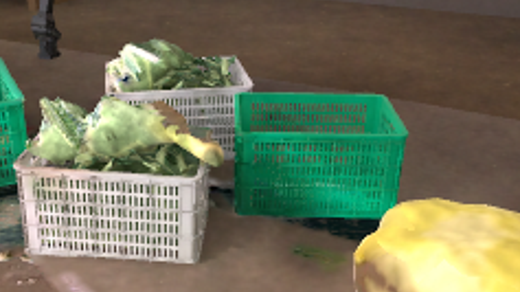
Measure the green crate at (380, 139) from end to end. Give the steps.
True span ≈ 51.7 cm
Opposite edges: (234, 154), (403, 154)
Apparent span = 403 - 234 = 169 px
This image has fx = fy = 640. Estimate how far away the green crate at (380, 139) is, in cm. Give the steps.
Distance from the camera = focal length × true span / apparent span = 640 × 51.7 / 169 = 195.8 cm
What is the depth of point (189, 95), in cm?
227.1
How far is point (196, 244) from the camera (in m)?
1.805
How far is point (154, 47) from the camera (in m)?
2.338
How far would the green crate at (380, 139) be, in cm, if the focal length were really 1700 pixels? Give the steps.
Distance from the camera = focal length × true span / apparent span = 1700 × 51.7 / 169 = 520.1 cm
